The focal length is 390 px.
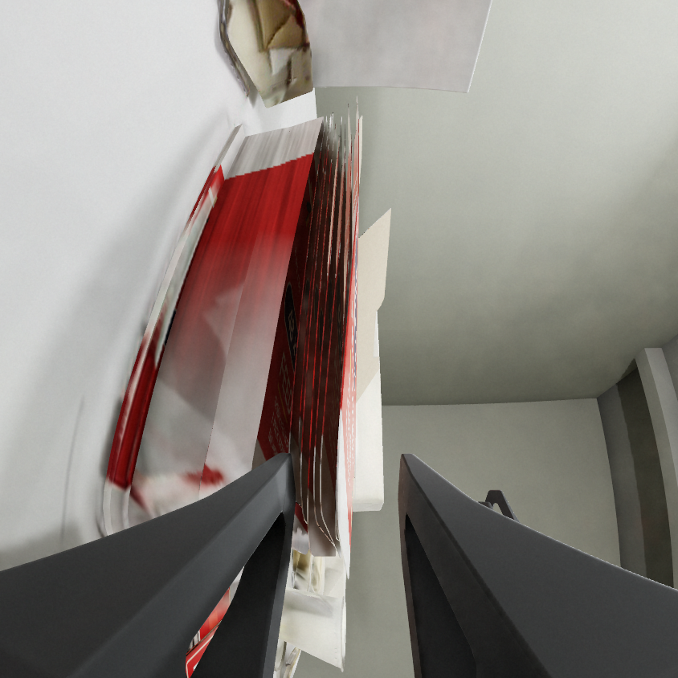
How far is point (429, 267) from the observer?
183.7 centimetres

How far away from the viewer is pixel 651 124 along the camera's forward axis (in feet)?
3.17

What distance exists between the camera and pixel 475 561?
3.5 cm

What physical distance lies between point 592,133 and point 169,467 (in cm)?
158.1

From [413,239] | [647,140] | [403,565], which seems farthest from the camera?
[413,239]

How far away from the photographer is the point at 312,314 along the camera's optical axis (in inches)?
6.38

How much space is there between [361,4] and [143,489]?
352 millimetres

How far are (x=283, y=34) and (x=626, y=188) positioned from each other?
168.1 centimetres

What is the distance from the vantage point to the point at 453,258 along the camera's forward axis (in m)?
1.77

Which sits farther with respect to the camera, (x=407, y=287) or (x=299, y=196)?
(x=407, y=287)

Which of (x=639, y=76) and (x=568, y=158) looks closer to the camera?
(x=639, y=76)

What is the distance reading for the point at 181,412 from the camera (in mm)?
142

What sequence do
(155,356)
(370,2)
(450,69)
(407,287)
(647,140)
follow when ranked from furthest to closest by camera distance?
(407,287), (647,140), (450,69), (370,2), (155,356)

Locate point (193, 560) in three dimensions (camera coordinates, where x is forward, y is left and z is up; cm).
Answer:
(3.6, 1.6, -2.4)

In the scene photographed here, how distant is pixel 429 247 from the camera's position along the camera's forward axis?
1.71 m

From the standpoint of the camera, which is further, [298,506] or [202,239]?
[298,506]

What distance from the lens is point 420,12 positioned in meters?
0.24

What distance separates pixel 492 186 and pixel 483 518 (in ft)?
5.17

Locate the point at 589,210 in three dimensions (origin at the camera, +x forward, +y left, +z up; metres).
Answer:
(1.408, -1.096, 0.565)

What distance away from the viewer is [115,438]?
0.418 feet

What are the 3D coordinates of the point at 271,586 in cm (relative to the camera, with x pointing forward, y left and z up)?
(6.6, 1.4, -4.9)

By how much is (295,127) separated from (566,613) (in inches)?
11.81

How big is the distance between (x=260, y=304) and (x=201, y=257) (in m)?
0.05
